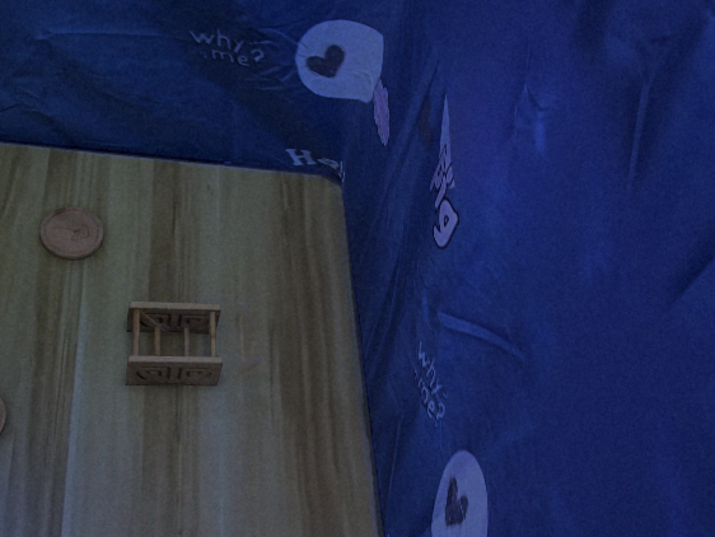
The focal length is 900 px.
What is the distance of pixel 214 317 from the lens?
3.564 ft

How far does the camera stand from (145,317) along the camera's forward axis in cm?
108.4

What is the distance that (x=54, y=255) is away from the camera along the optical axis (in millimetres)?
1136

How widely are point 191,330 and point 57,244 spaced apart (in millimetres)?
202

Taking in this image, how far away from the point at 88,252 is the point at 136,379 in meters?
0.190

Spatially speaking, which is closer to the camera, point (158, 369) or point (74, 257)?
point (158, 369)

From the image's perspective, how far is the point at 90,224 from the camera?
1.169 meters

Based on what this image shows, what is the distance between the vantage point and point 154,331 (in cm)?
110.4

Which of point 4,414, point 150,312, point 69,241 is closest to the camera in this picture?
point 4,414

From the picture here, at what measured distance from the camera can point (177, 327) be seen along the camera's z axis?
1113 millimetres

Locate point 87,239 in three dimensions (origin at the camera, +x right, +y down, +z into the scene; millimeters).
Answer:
(-346, -36, 1155)

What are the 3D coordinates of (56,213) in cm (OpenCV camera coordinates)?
(-38.7, -7.1, 116.4)

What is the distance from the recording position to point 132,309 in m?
1.066

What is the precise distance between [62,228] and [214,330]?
9.94 inches

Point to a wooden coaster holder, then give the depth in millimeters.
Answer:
(139, 365), 1033 millimeters

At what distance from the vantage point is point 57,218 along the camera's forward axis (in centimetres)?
116.1

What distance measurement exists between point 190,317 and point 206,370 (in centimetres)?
7.4

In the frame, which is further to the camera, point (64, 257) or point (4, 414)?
point (64, 257)
